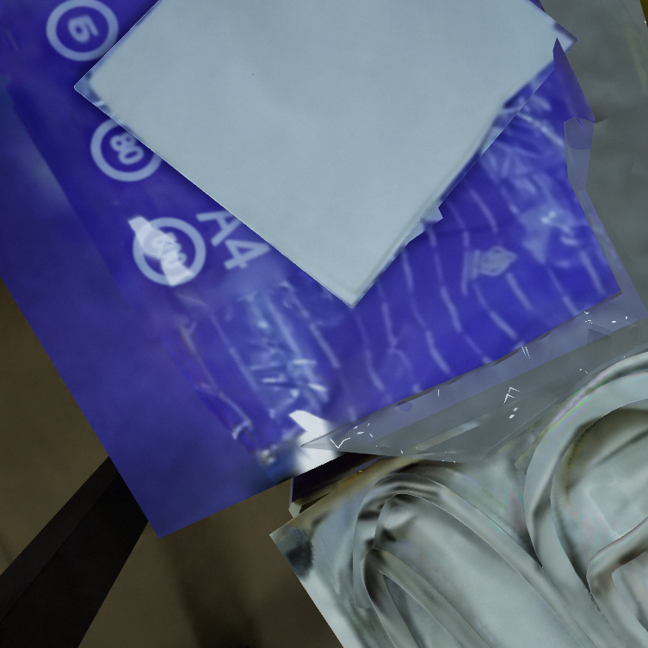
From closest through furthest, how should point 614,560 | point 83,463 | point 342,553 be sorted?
point 614,560 < point 342,553 < point 83,463

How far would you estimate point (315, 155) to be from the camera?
0.578m

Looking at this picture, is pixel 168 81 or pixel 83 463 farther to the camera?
pixel 83 463

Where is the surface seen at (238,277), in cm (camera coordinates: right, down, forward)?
(-4.9, -2.7, 57.8)

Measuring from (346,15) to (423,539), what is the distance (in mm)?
303

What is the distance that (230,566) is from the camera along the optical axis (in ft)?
3.377

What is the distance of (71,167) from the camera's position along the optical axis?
0.581m

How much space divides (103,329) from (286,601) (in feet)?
1.758

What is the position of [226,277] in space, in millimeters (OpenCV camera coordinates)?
(-56, -27, 578)

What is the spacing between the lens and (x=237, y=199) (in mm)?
574

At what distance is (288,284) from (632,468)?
0.225 metres

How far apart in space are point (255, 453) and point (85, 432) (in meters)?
0.468

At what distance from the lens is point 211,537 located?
3.367 feet

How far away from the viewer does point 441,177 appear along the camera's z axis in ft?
1.912

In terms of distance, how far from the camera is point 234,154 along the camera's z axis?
574 mm

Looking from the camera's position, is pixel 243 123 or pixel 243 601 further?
pixel 243 601

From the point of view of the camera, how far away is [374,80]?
0.580 metres
